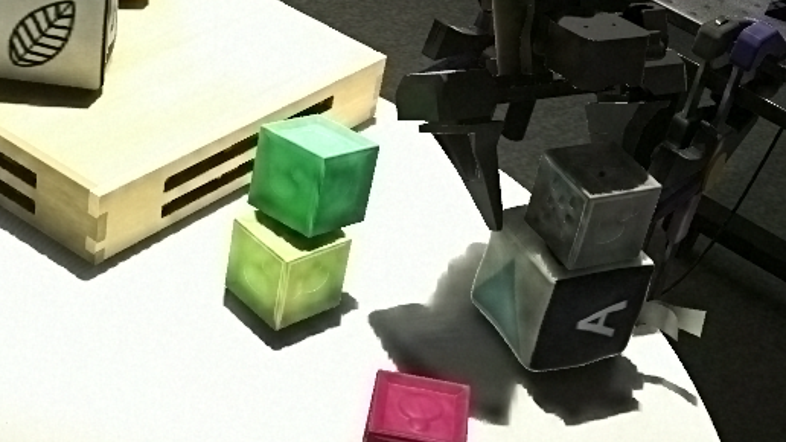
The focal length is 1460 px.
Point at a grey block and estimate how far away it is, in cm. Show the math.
Pixel: (596, 206)
Opposite edges: (533, 188), (650, 221)
Size in pixels = sqrt((650 - 533)^2 + (221 - 188)^2) = 122 px
True size: about 7.4 cm
Distance = focal length * true size / size in pixels = 1460 * 7.4 / 122 = 88.6 cm
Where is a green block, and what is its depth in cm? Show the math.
Pixel: (325, 166)
Opposite edges: (254, 163), (371, 188)
Size in pixels = sqrt((371 - 254)^2 + (188 - 163)^2) = 120 px
True size: about 7.5 cm
Distance = focal length * true size / size in pixels = 1460 * 7.5 / 120 = 91.2 cm
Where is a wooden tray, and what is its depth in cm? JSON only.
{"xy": [98, 176], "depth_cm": 91.4}
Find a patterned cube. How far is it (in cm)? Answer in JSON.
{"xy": [52, 19], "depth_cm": 95.0}
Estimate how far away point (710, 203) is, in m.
2.396
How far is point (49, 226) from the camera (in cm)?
93.6
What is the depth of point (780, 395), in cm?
219.0
